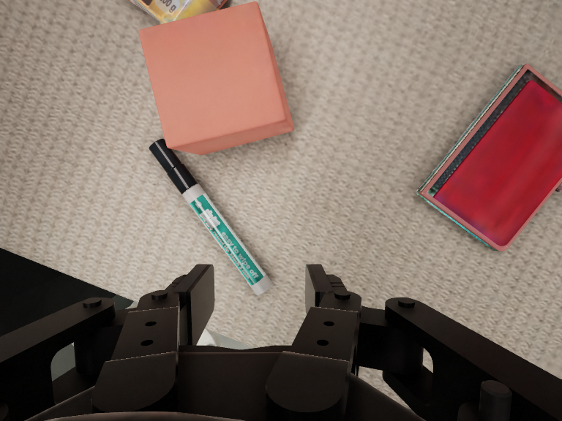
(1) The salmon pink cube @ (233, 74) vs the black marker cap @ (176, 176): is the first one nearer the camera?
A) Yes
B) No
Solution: A
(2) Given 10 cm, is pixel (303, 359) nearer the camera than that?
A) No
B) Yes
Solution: B
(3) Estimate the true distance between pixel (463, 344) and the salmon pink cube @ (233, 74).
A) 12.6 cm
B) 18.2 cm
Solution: B
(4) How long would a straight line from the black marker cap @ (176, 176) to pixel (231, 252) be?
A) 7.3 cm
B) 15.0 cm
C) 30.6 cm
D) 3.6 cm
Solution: A
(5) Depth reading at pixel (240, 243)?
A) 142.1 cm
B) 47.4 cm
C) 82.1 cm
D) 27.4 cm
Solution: D
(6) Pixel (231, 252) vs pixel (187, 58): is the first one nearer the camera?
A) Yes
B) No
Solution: B
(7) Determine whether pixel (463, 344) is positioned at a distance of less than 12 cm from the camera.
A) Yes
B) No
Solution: A
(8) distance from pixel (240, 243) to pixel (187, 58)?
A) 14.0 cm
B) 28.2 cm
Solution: A
